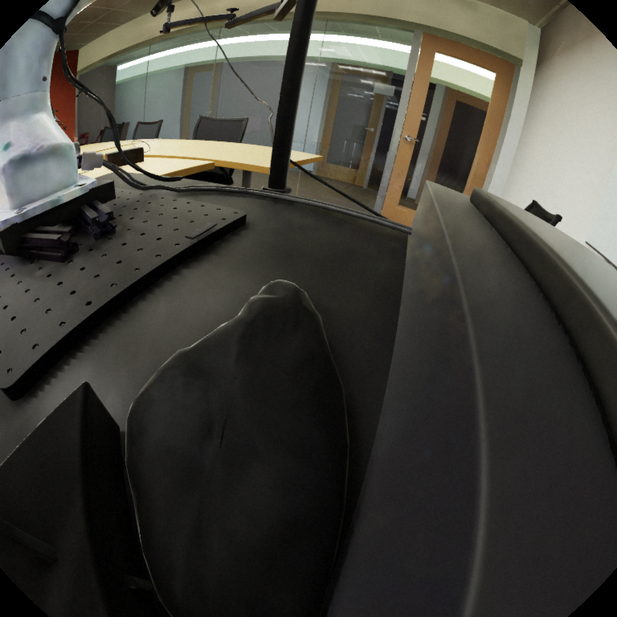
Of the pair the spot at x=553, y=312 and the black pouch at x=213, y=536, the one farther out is the spot at x=553, y=312.
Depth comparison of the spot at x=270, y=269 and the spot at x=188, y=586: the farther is the spot at x=270, y=269.
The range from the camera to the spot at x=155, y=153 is 120 cm.
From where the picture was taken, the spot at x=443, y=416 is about 6 cm away.
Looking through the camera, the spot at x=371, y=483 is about 10 cm away.
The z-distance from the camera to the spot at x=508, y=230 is 15 cm.
